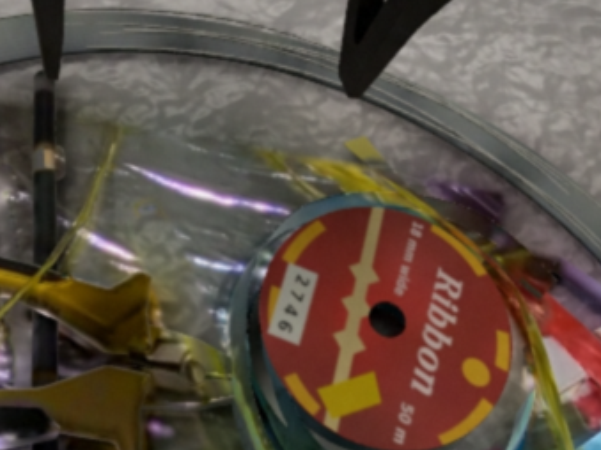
> Can you measure the ribbon spool @ (374, 282) to point (305, 300)?
2.3 centimetres.
> I want to know how far point (311, 238) is from the camera.
31.3 centimetres.
> How far away does point (50, 312) sit from the point where this was shot?
29.7 centimetres.
> In terms of distance to the camera, which is greater: point (73, 302) or point (577, 353)?
Point (577, 353).
> Tell me if point (305, 300) is nearer to the camera than 20 centimetres. Answer yes or no.
No.
